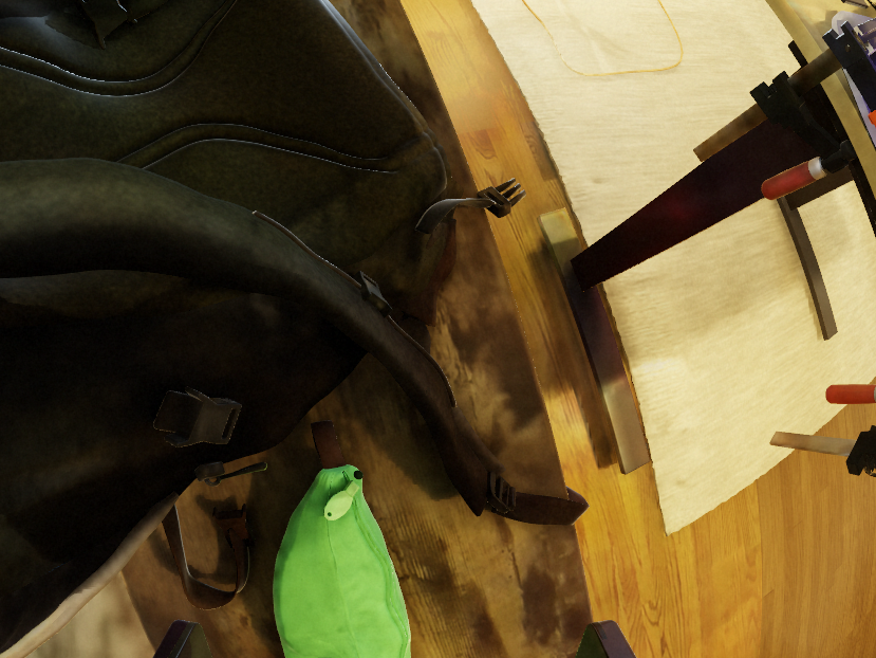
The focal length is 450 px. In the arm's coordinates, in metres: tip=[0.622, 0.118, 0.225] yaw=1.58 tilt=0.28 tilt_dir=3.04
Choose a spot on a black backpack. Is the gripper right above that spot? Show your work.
Black backpack: at (173, 151)
Going straight down, the gripper lands at: (387, 474)
Error right in the image ≈ -0.120 m
Error up in the image ≈ 0.185 m
Image right, in the arm's axes = (cos(yaw), sin(yaw)) = (cos(1.58), sin(1.58)) = (-0.009, 1.000)
Image up, in the arm's axes = (-sin(yaw), cos(yaw)) = (-1.000, -0.009)
Move = error right × image right + error up × image up = -0.120 × (-0.009, 1.000) + 0.185 × (-1.000, -0.009) = (-0.184, -0.122) m
Target = tip + move = (0.622, 0.118) + (-0.184, -0.122) = (0.438, -0.004) m
Distance to move = √((-0.184)² + (-0.122)²) = 0.221 m
Lined up (within 0.02 m)? 0.221 ≥ 0.02, so no
